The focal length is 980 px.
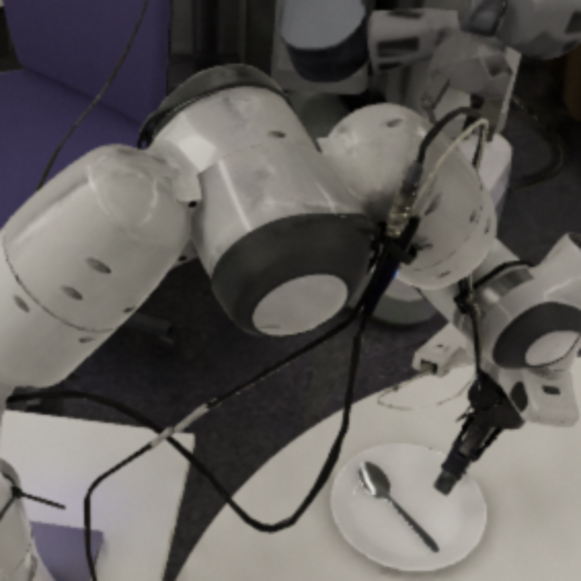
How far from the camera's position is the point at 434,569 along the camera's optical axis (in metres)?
1.13

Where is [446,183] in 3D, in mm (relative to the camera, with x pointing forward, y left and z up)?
(726, -113, 77)

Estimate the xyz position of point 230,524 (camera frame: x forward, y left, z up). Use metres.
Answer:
(1.182, 0.072, -0.285)

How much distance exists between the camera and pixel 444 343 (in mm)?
1113

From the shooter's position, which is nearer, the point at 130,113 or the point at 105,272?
the point at 105,272

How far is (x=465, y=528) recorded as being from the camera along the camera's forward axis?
118.7cm

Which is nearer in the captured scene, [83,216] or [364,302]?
[83,216]

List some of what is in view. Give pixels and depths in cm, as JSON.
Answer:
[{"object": "white plate", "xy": [354, 516], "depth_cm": 119.5}]

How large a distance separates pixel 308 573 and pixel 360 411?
0.875 ft

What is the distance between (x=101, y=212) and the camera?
0.64m

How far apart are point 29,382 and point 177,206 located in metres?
0.18

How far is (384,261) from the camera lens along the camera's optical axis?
693 mm

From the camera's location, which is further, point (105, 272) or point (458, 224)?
point (458, 224)

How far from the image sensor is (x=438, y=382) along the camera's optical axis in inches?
54.34

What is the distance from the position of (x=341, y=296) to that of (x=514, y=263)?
37.4 centimetres

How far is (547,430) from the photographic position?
1325 mm

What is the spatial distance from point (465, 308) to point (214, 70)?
0.39 meters

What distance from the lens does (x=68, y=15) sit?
204.7cm
